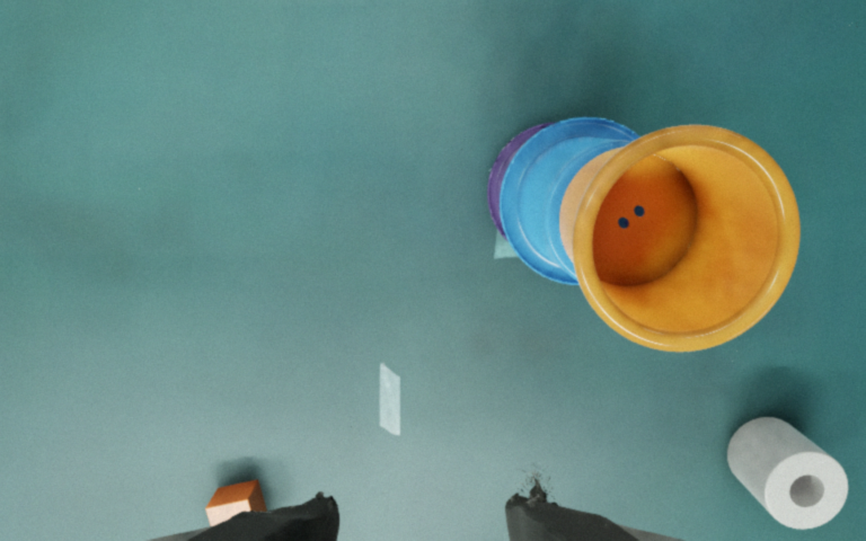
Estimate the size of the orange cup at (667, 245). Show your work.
Real span ≈ 6.0 cm
Edges: (579, 283), (793, 192)
Span in the image = √((793 − 579)² + (283 − 192)²) = 233 px
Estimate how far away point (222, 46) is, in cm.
37.6
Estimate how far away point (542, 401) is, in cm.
41.1
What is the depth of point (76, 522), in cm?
42.3
